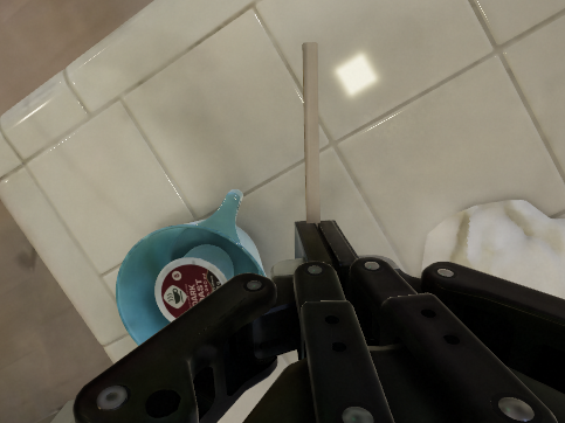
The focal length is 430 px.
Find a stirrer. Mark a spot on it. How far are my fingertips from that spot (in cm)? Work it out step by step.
Where the fingertips would meet: at (312, 244), depth ≈ 16.9 cm
Stirrer: at (308, 73), depth ≈ 15.0 cm
Forward = object depth - fingertip depth = 15.0 - 16.9 = -1.9 cm
Right of the fingertips ≈ -0.5 cm
Down from the fingertips ≈ -6.2 cm
Straight-line distance = sqrt(forward^2 + right^2 + down^2) = sqrt((-1.9)^2 + (-0.5)^2 + (-6.2)^2) = 6.5 cm
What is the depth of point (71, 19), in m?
1.246
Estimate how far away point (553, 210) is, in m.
0.274
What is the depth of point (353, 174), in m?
0.291
